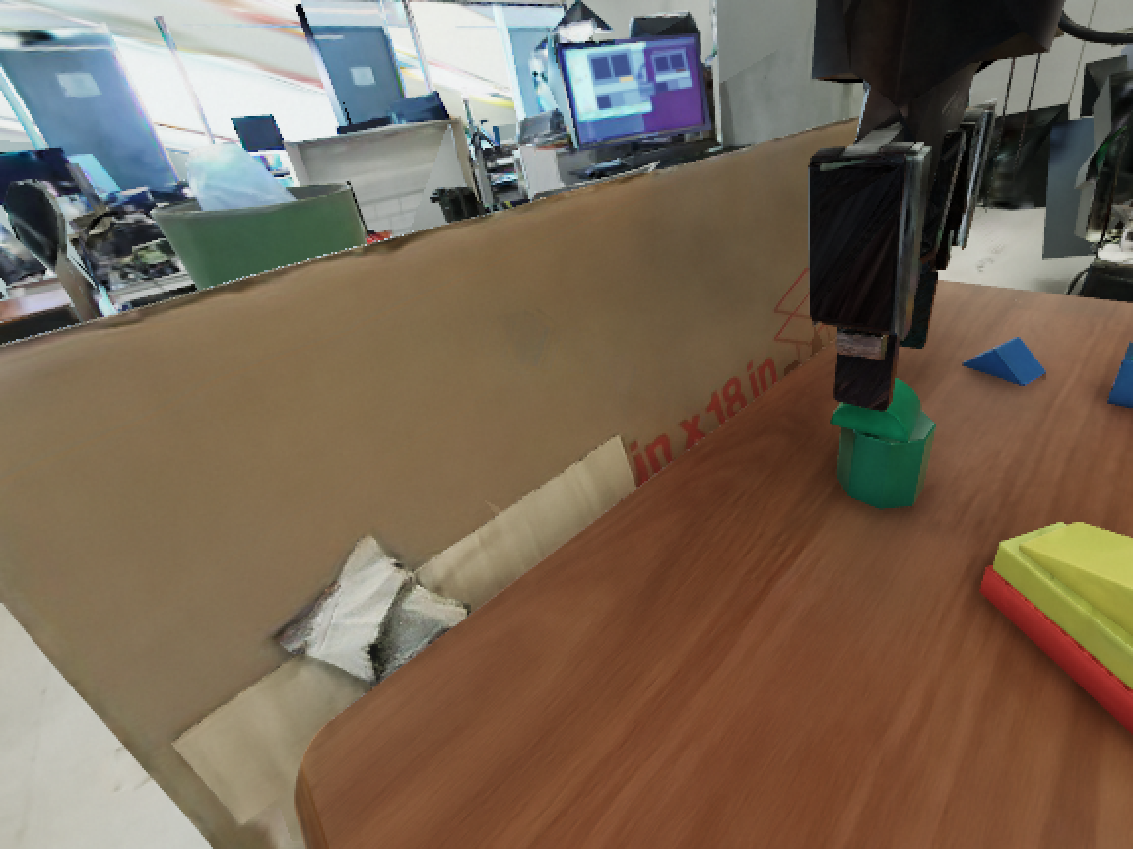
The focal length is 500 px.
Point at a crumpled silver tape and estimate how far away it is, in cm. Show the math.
Position in the image: (361, 611)
Opposite edges: (327, 587), (415, 655)
Size in pixels = √((415 - 327)² + (655 - 587)²) = 111 px
Actual size ≈ 4.7 cm
Distance = focal length × actual size / size in pixels = 500 × 4.7 / 111 = 21.2 cm
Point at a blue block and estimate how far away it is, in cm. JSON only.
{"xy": [1025, 369], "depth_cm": 32.8}
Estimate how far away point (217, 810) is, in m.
0.183
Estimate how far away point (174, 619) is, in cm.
17.3
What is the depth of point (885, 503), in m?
0.243
